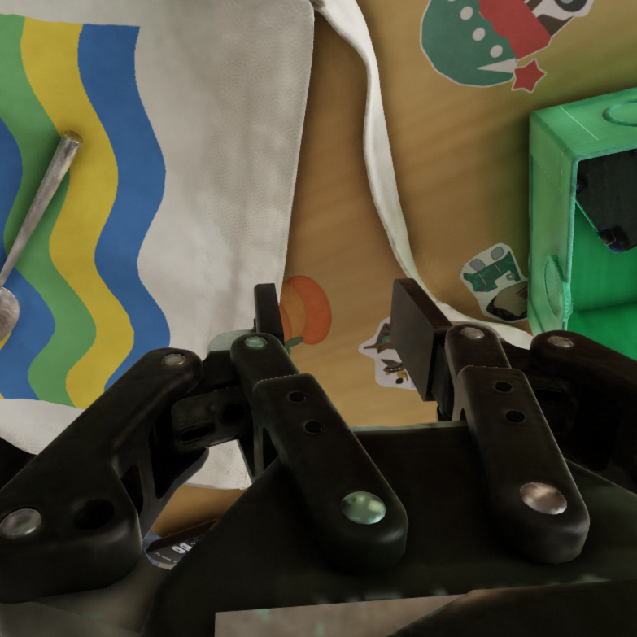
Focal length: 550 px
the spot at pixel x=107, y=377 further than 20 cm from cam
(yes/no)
yes

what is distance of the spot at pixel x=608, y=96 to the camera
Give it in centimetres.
24.0 cm

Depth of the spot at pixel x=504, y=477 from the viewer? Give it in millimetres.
81 mm

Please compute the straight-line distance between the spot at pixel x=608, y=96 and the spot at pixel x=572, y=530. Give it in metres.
0.227 m

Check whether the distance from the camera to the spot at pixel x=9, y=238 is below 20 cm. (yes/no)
no

